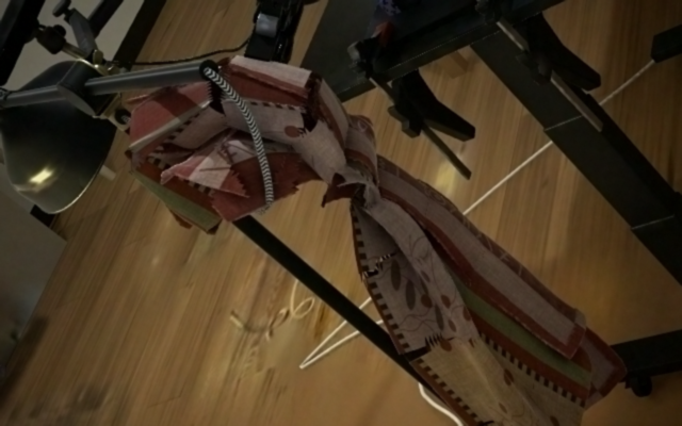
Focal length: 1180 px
i need the depth for the black lamp stand near (78, 97)
(A) 7 ft
(B) 4 ft
B
Checking: how far is the red striped cloth near (480, 301) from my camera right now?
(A) 2 ft
(B) 5 ft
(C) 3 ft
C
distance from camera to the spot at (619, 96)?
(A) 5 ft
(B) 9 ft
B
What's the z-distance of the spot at (58, 178) from the camera?
(A) 9 ft
(B) 5 ft
B
Quick one: the spot at (309, 415) or the spot at (558, 68), which is farther out from the camera?
(A) the spot at (309, 415)
(B) the spot at (558, 68)
A
From the camera's point of view, how much farther is the spot at (488, 186) than the spot at (654, 198)?
(A) 2 ft
(B) 4 ft
B
How far back from the lens is the spot at (333, 360)?
(A) 9 ft
(B) 21 ft
(C) 31 ft
(D) 14 ft
A
Q: distance between the spot at (654, 198) and the black lamp stand near (78, 97)?
(A) 1 ft
(B) 3 ft
(C) 2 ft
B
